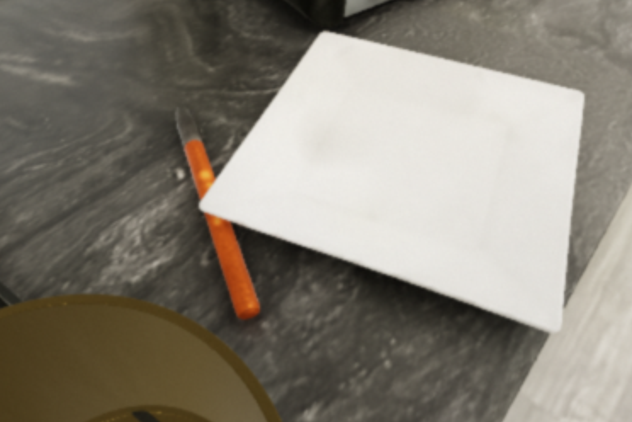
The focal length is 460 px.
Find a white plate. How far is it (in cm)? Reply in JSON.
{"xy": [410, 136], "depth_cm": 28.8}
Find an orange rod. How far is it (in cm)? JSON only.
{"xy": [225, 233], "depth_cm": 23.9}
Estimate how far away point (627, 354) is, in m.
1.109
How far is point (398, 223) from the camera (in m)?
0.247
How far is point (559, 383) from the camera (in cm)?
106.7
